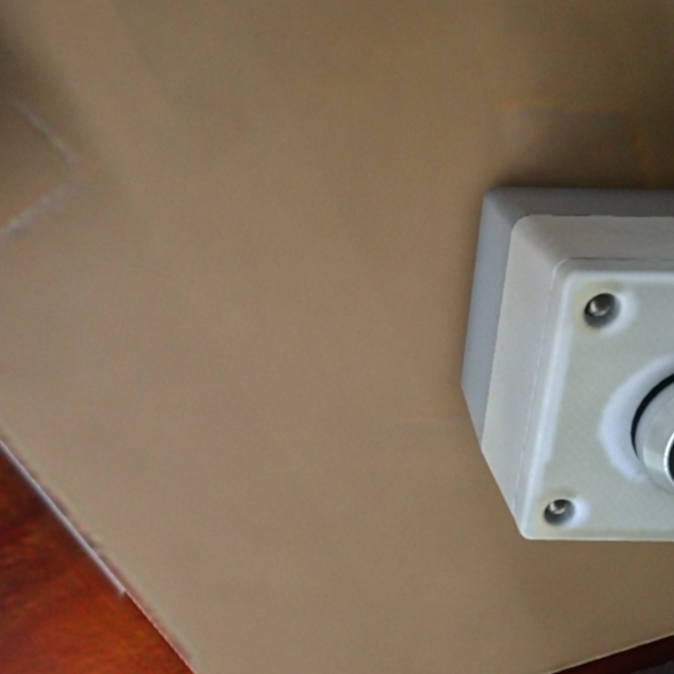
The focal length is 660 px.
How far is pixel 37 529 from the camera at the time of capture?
0.27m

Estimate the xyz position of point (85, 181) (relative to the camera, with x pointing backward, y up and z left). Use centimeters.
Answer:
(-19.6, 4.7, 7.5)

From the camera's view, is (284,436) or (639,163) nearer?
(639,163)

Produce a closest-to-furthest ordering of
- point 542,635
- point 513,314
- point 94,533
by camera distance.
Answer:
point 513,314 < point 94,533 < point 542,635

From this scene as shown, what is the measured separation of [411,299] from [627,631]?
0.590 ft

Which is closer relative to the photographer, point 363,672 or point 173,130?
point 173,130

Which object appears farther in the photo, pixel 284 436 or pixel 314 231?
pixel 284 436

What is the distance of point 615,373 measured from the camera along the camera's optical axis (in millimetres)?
143

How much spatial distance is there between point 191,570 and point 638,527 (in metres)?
0.17

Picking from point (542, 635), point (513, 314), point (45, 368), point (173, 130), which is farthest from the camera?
point (542, 635)

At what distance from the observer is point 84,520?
0.25 m

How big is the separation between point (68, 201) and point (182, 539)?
0.14 metres

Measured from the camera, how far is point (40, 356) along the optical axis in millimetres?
221

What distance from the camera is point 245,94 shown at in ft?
0.61

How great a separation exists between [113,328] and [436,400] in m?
0.11

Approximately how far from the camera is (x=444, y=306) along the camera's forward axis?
216 mm

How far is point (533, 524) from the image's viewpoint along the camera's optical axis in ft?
0.53

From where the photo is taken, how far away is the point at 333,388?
229 mm

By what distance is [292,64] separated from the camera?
18.3cm

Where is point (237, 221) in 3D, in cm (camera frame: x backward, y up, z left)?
(-20.2, 3.5, 3.1)

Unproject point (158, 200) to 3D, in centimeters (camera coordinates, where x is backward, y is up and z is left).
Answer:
(-19.9, 4.2, 5.4)

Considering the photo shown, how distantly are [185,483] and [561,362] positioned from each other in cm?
15.4

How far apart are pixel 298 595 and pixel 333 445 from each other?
0.244 ft
